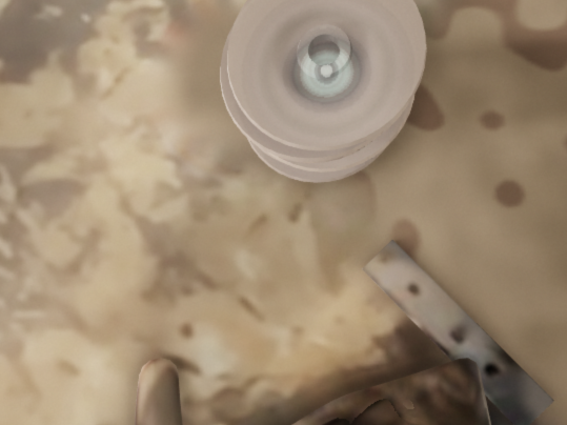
nearer the camera? pixel column 430, row 325 or pixel column 252, row 17
Reply in plain English. Answer: Pixel column 252, row 17, I think.
Range to pixel column 466, row 393? Reply in plain English. Answer: 33.2 centimetres from the camera.
If I'm looking through this camera, how far away is the perforated steel flat bar near column 502, row 391? Reply in plain English. Answer: I'd say 34.5 centimetres.
